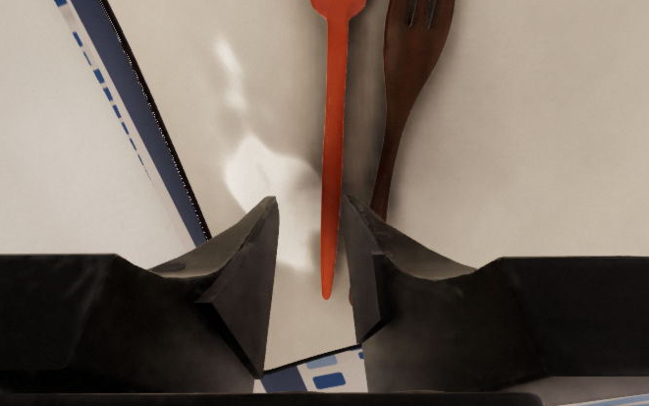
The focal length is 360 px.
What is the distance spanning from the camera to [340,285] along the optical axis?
0.183 m

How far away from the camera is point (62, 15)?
147 millimetres

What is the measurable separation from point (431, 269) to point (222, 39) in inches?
4.60

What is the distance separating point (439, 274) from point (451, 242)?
0.116m

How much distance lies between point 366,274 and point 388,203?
0.072m

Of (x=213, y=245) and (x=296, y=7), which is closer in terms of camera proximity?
(x=213, y=245)

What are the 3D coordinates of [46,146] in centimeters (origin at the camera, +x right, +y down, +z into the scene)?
(-13.8, -2.8, 17.2)

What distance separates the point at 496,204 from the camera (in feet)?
0.551

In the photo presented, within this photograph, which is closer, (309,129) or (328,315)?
(309,129)

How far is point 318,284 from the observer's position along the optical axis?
0.596ft

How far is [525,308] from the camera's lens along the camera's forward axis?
33 mm

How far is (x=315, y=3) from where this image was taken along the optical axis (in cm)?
12.7

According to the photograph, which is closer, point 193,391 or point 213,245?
point 193,391

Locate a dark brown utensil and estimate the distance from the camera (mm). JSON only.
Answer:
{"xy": [402, 87], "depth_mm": 138}

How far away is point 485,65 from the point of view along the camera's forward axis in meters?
0.145

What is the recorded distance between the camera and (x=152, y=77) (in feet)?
0.449

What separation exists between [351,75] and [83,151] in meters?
0.137

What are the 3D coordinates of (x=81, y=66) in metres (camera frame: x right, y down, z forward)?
(-0.110, -0.062, 0.157)
